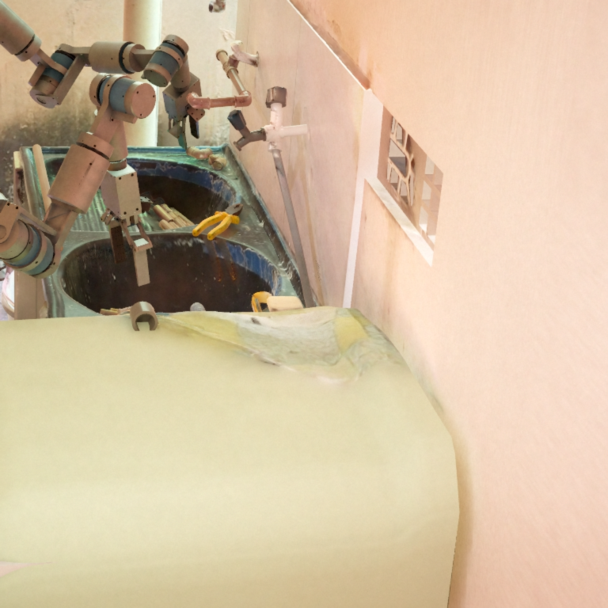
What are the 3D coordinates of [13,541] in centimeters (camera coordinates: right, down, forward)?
(-37.4, 30.6, 190.9)

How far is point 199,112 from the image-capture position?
3.388m

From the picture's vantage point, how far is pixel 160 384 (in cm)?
221.5

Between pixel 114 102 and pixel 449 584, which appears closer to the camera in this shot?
pixel 449 584

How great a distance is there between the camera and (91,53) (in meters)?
3.281

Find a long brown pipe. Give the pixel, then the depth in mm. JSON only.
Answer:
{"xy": [37, 154], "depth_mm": 3425}

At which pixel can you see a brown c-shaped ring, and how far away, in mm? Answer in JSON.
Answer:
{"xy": [136, 312], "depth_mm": 2363}

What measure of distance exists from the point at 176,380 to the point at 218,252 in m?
0.925

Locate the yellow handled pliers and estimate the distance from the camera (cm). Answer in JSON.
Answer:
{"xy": [232, 218], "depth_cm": 318.3}

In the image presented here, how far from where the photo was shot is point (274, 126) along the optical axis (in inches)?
112.07

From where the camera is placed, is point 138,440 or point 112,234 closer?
point 138,440

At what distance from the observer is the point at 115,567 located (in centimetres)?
192.9

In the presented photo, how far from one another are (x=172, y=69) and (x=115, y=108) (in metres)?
0.736

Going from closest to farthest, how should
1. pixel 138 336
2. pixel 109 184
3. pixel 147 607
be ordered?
1. pixel 147 607
2. pixel 138 336
3. pixel 109 184

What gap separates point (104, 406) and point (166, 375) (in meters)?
0.132

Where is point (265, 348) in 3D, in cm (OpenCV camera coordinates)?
(-6.1, 7.1, 234.5)

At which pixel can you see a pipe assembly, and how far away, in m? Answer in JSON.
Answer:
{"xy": [242, 57], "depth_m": 3.257}

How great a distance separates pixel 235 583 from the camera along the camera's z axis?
1.983 metres

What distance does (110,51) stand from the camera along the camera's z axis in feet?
10.652

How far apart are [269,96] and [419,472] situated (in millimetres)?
1071

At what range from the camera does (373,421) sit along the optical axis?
2137 mm
